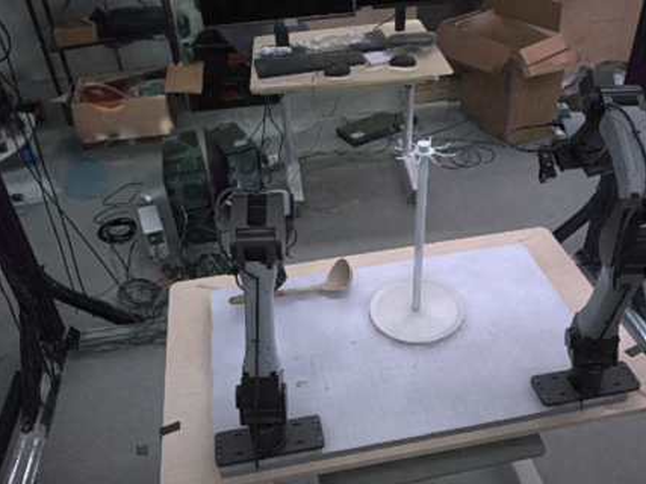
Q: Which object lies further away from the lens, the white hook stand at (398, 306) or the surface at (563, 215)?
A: the surface at (563, 215)
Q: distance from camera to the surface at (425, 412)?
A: 1.21 metres
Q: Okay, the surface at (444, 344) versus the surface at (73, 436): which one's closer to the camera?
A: the surface at (444, 344)
